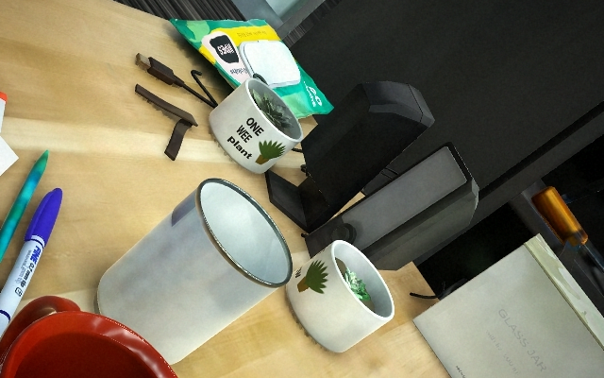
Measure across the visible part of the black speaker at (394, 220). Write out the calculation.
Actual size ≈ 7.7 cm
Edge pixels: (374, 189), (419, 257)
Size in the image = √((419 - 374)² + (257 - 189)²) = 82 px
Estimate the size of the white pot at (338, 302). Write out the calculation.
Actual size ≈ 7.8 cm
Edge pixels: (310, 259), (367, 335)
Size in the image = √((367 - 310)² + (335 - 259)²) = 95 px
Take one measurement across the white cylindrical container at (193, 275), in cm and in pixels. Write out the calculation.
Actual size ≈ 6.8 cm
Edge pixels: (151, 230), (234, 320)
Size in the image = √((234 - 151)² + (320 - 230)²) = 122 px
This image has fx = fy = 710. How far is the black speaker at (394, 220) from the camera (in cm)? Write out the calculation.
Distance = focal length × actual size / size in the image = 710 × 7.7 / 82 = 66.7 cm
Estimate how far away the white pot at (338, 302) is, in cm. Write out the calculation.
Distance = focal length × actual size / size in the image = 710 × 7.8 / 95 = 58.3 cm
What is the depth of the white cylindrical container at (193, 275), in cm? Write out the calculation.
Distance = focal length × actual size / size in the image = 710 × 6.8 / 122 = 39.6 cm
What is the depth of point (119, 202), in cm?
49.6
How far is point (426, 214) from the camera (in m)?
0.629
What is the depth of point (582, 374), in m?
0.710
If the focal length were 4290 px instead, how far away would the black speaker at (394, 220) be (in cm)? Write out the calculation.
Distance = focal length × actual size / size in the image = 4290 × 7.7 / 82 = 402.8 cm
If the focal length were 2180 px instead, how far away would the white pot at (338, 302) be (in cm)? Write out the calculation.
Distance = focal length × actual size / size in the image = 2180 × 7.8 / 95 = 179.0 cm
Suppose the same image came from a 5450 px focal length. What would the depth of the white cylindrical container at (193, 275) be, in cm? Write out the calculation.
Distance = focal length × actual size / size in the image = 5450 × 6.8 / 122 = 303.8 cm
